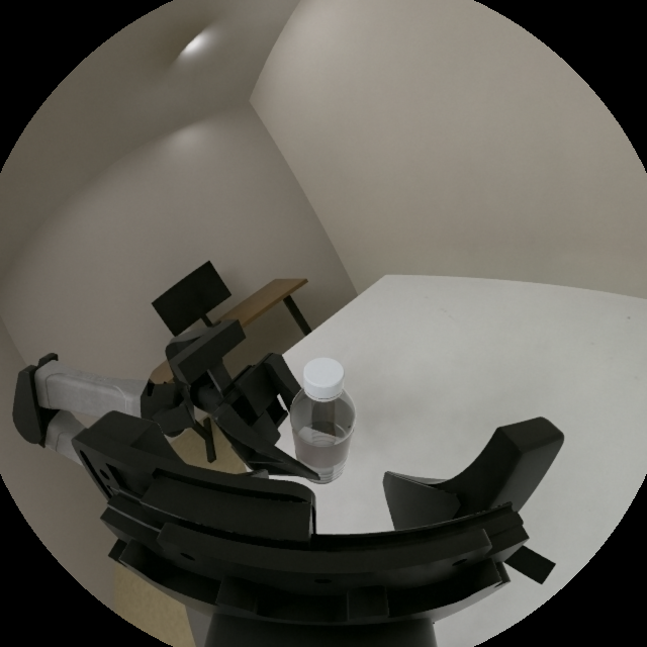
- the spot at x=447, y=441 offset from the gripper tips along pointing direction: 6.0in
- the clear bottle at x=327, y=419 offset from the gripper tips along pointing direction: 1.7in
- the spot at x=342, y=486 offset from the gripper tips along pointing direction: 5.8in
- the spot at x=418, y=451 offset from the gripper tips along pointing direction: 6.2in
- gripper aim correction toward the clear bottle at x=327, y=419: right by 0.0in and up by 0.7in
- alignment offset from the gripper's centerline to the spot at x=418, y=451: right by 5.4in and down by 5.4in
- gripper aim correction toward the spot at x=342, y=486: right by 1.0in and down by 7.9in
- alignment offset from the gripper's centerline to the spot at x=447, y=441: right by 7.1in and down by 4.6in
